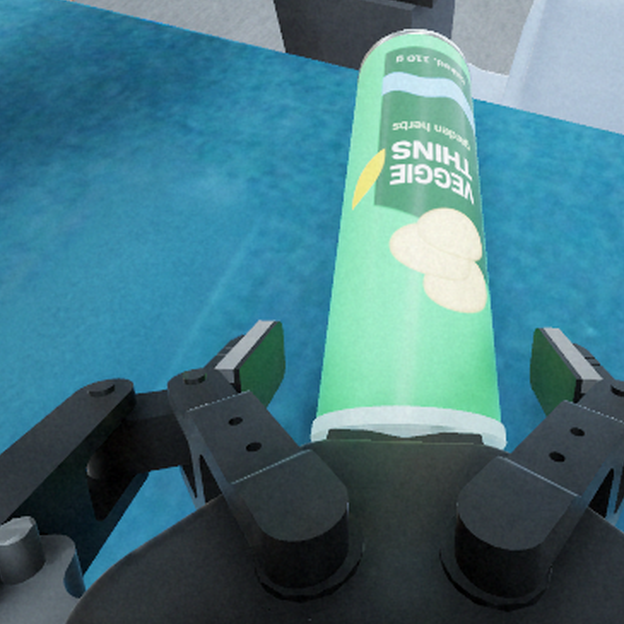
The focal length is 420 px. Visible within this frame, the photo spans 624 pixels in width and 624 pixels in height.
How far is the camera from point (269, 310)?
22.5 centimetres

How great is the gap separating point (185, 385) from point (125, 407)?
0.01 meters

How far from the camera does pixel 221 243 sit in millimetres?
250

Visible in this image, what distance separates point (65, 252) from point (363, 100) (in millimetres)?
183

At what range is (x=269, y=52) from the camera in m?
0.33

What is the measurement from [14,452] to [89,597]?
0.128 ft

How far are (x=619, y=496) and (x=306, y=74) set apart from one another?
0.32 meters

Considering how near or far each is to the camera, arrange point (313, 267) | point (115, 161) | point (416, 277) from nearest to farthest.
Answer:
point (416, 277), point (313, 267), point (115, 161)

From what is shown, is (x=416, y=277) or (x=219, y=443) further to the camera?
(x=416, y=277)

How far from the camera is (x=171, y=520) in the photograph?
191 millimetres

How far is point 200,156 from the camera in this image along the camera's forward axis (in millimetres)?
284

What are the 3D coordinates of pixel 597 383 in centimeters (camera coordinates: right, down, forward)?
(6.9, 1.7, 9.0)

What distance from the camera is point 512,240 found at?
215mm

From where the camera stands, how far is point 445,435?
0.272 ft

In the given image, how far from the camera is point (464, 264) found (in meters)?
0.15

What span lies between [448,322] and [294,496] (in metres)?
0.09

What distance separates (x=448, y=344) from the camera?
131mm

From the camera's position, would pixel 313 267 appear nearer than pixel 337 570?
No

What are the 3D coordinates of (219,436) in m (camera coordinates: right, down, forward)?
(-0.014, 0.021, 0.079)

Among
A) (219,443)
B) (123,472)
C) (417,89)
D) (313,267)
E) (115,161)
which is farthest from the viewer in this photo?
(115,161)

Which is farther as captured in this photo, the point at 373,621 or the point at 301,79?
the point at 301,79

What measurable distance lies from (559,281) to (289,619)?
204mm

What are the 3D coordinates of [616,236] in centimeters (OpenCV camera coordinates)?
(17.2, -4.3, 20.2)
